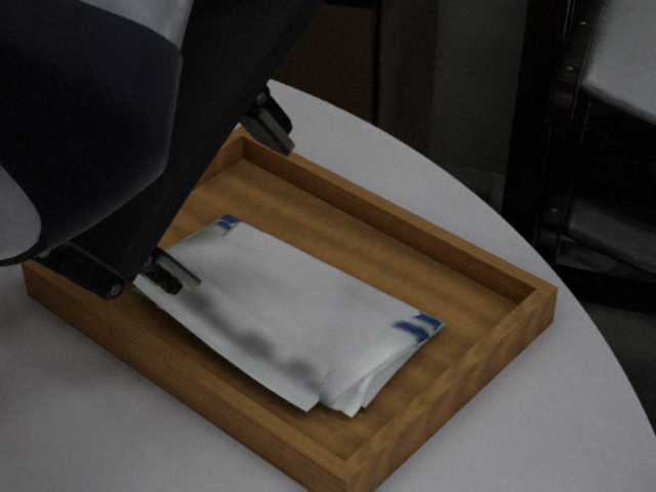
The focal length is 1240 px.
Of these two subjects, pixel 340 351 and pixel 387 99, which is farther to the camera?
pixel 387 99

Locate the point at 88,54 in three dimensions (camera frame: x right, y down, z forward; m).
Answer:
(-0.044, -0.035, 0.229)

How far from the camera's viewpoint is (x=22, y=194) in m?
0.239

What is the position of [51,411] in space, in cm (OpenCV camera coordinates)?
(-13.7, 8.2, 61.3)

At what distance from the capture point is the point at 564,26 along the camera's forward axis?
3.715ft

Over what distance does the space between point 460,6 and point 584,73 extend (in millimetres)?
614

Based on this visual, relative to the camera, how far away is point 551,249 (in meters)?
1.186

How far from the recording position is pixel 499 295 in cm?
66.5

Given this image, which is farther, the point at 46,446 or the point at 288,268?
the point at 288,268

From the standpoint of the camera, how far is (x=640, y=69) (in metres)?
1.166

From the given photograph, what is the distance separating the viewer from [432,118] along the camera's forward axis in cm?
182.1

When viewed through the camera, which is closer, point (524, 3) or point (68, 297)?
point (68, 297)

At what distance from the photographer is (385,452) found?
565 mm

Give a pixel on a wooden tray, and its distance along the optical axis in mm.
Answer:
(518, 332), 628 mm

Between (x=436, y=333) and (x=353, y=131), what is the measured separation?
204mm

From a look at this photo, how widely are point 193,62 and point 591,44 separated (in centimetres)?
85.6

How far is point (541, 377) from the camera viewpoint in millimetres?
629

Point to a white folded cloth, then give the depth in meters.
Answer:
(316, 305), 0.646 meters

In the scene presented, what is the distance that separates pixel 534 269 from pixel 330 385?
156mm
